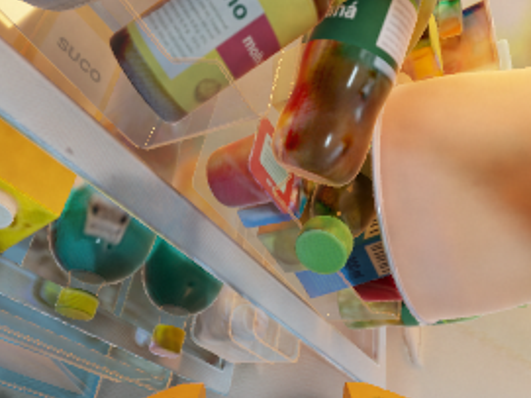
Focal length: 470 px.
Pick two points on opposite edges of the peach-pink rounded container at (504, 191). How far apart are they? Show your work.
Actual size ≈ 13.6 cm
Edge pixels: (476, 72), (510, 309)
Size in pixels = √((510 - 476)² + (309 - 72)²) = 239 px
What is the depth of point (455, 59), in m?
0.416
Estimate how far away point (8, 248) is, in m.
0.370
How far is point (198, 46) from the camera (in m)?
0.204
